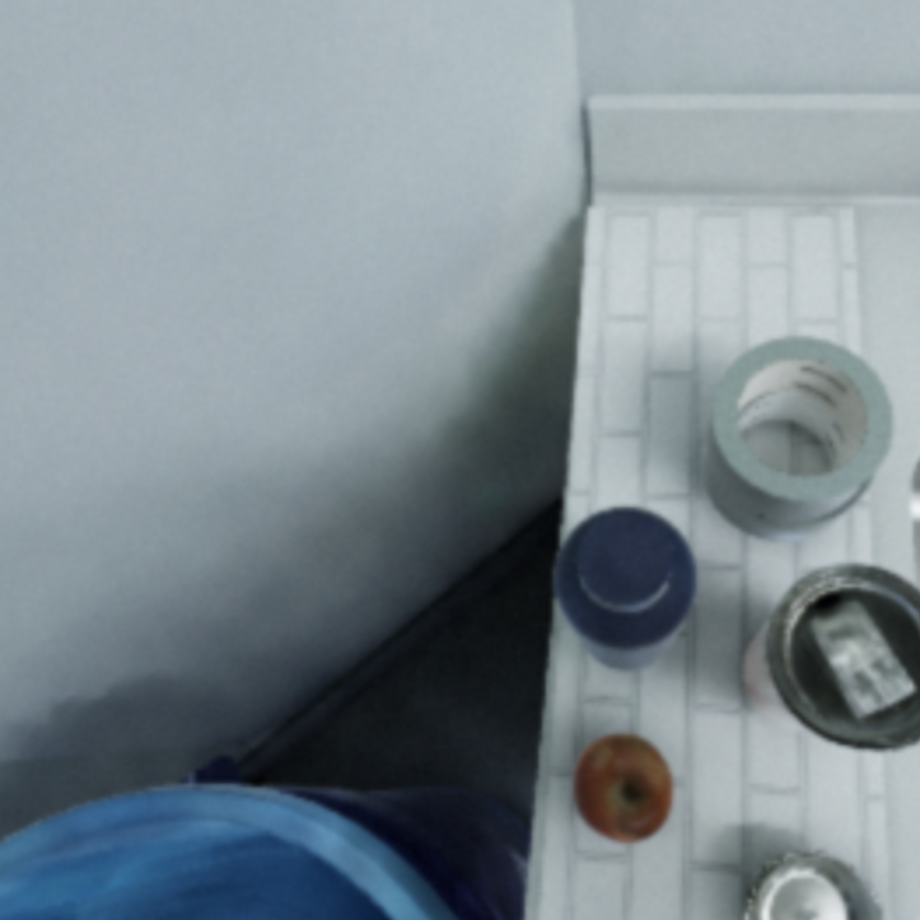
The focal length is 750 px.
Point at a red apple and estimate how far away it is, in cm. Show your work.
Position in the image: (610, 767)
Edge pixels: (574, 787), (671, 787)
Apparent size = 671 - 574 = 97 px
Real size: about 5.9 cm
Distance from the camera = focal length * real size / apparent size = 750 * 5.9 / 97 = 45.6 cm
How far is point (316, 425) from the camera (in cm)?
68.0
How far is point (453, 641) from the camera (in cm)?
142.7
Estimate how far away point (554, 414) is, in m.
1.016
